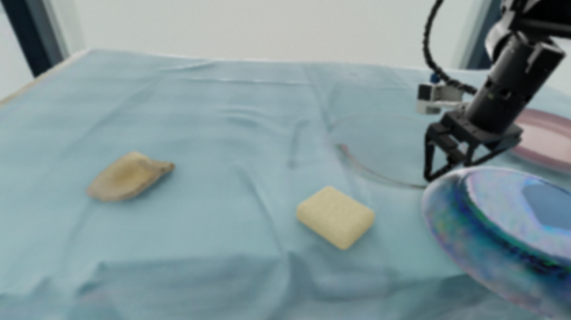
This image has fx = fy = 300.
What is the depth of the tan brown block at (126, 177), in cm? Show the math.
Actual span ≈ 8.4 cm
Edges: (94, 200), (152, 159)
Span in pixels = √((152 − 94)² + (200 − 159)²) = 71 px
Distance from the camera = focal length × actual span / span in pixels = 300 × 8.4 / 71 = 35.5 cm
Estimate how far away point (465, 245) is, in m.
0.33
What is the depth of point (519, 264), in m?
0.30
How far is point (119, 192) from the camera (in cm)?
35.5
